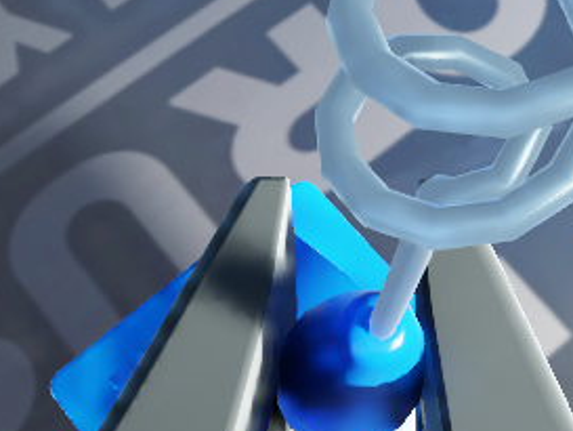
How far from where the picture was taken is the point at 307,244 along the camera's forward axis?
0.429 ft

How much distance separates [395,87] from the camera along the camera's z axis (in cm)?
3.6

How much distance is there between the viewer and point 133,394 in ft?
0.240

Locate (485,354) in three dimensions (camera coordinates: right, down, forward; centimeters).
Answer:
(1.2, 0.8, 7.5)

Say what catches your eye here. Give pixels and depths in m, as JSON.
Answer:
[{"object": "blue stand", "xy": [364, 366], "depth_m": 0.072}]

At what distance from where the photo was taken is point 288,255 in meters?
0.098

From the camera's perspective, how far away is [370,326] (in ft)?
0.233

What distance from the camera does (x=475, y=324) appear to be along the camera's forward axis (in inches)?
3.05

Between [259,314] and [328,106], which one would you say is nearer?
[328,106]

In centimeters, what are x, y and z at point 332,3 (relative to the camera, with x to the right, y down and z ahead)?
(0.1, -0.6, 3.8)

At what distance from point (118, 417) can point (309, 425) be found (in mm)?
17

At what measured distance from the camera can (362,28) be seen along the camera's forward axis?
37 mm

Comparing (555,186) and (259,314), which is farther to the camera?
(259,314)

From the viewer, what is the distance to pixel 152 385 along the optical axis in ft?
0.242
